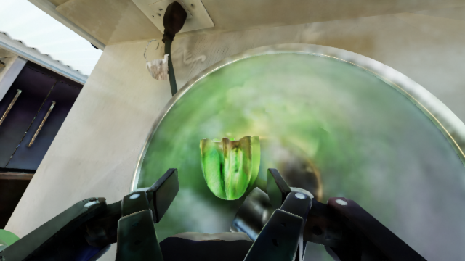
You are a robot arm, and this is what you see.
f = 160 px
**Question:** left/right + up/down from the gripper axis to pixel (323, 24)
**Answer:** right: 0.121 metres, up: 0.158 metres

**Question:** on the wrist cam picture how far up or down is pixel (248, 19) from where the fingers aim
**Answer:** up: 0.180 metres

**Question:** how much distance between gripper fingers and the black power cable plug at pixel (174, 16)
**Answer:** 0.231 metres

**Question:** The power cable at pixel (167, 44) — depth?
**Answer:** 0.223 metres

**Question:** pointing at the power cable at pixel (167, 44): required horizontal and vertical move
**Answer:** left: 0.085 metres, up: 0.144 metres

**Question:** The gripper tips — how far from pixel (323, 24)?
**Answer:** 0.215 metres

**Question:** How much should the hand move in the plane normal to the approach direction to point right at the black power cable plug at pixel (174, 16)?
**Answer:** left: 0.075 metres, up: 0.184 metres

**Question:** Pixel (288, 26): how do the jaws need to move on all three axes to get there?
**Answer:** right: 0.084 metres, up: 0.165 metres, forward: 0.105 metres

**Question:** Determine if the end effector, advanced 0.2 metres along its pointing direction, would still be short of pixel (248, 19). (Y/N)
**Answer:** N

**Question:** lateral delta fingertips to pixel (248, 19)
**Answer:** right: 0.031 metres

